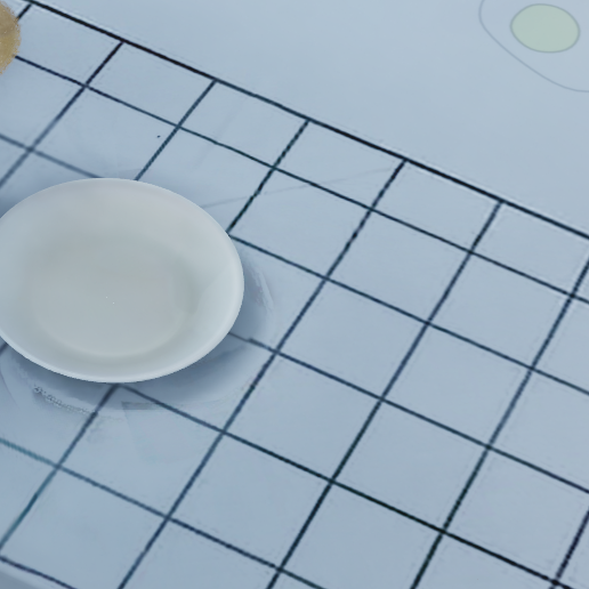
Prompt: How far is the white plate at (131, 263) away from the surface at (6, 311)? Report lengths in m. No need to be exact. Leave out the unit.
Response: 0.1

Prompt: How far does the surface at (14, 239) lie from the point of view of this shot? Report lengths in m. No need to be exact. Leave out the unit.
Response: 1.3

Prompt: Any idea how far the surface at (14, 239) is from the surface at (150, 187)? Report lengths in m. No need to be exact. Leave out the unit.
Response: 0.1

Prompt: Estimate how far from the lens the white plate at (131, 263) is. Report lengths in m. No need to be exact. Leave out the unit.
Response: 1.3

